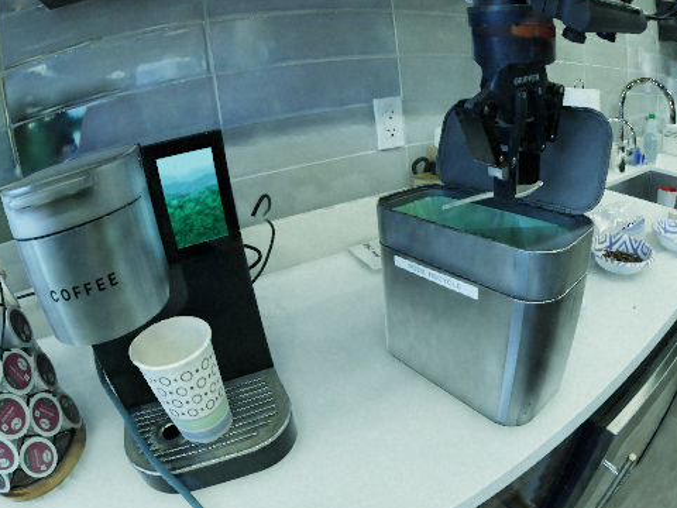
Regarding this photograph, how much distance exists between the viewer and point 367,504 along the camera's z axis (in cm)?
31.7

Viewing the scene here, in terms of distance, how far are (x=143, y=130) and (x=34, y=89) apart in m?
0.234

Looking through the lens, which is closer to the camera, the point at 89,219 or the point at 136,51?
the point at 89,219

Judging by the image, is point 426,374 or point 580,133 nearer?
point 580,133

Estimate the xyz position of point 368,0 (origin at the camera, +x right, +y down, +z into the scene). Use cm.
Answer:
(6.2, -53.8, 70.6)

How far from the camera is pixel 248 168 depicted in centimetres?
73.2

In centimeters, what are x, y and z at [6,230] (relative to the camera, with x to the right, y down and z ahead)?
(-63.6, -3.5, 55.4)

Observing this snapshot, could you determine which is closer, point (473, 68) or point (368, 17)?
point (368, 17)

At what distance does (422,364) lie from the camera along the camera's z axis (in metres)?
0.465

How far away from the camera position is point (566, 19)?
174mm

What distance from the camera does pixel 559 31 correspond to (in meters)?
0.960

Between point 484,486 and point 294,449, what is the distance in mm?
204

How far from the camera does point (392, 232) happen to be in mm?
430

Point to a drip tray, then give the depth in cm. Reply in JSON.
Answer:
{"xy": [212, 479], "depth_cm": 34.2}

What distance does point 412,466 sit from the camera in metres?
0.351

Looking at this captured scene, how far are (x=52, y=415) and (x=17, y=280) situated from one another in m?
0.420

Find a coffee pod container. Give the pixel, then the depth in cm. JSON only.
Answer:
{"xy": [30, 442], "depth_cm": 30.0}

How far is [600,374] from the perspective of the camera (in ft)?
1.329

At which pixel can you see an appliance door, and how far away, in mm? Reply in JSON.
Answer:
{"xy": [641, 407], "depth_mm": 398}

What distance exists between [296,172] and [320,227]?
0.127m
